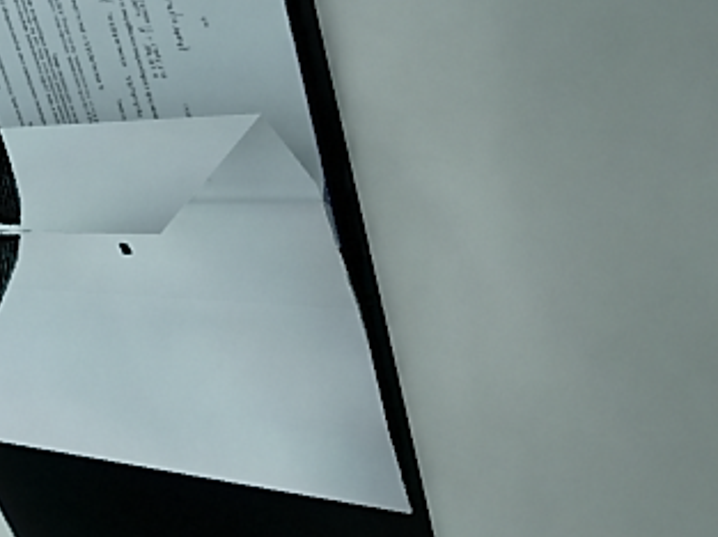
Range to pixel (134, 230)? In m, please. 0.232 m
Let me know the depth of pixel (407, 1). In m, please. 0.283 m
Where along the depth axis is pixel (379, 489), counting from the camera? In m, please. 0.429 m
